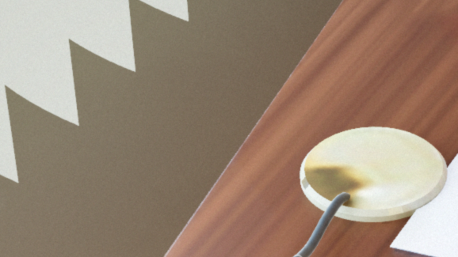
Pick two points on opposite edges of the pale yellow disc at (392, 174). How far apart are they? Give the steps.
Actual span ≈ 6.5 cm
Endpoints: (300, 174), (447, 174)
Span in the image = 447 − 300 = 147 px
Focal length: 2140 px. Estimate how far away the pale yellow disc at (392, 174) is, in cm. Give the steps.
Depth = focal length × actual span / span in the image = 2140 × 6.5 / 147 = 94.6 cm
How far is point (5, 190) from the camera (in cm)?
223.4
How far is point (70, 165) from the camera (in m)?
2.260
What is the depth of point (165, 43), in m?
2.433
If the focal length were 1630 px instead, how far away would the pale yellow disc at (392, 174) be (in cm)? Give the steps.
Depth = focal length × actual span / span in the image = 1630 × 6.5 / 147 = 72.1 cm
